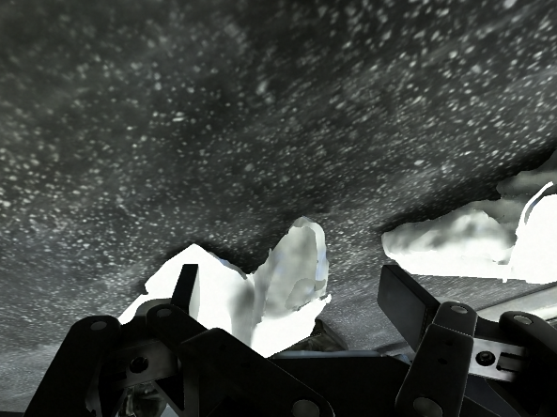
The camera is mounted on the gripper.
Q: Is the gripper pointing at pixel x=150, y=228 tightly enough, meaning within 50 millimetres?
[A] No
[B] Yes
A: A
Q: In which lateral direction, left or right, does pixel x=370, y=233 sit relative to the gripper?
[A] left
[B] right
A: B
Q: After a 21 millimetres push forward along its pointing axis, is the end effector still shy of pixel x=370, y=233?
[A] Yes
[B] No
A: A
